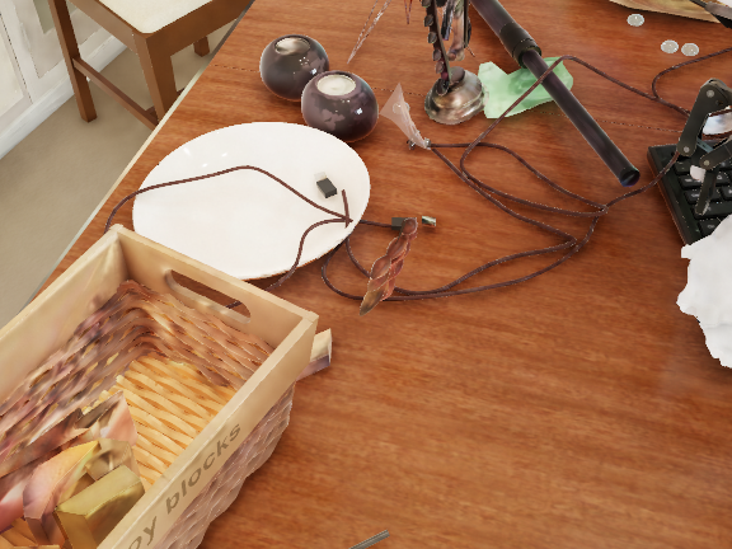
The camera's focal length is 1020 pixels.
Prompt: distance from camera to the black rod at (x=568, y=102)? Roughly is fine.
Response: 39in.

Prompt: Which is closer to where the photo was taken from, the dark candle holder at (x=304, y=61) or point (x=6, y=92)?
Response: The dark candle holder at (x=304, y=61).

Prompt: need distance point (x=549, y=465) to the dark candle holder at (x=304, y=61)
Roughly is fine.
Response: 20in.

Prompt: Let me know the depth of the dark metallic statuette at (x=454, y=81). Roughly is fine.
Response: 41in.

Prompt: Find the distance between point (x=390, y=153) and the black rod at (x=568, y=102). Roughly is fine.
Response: 7in.

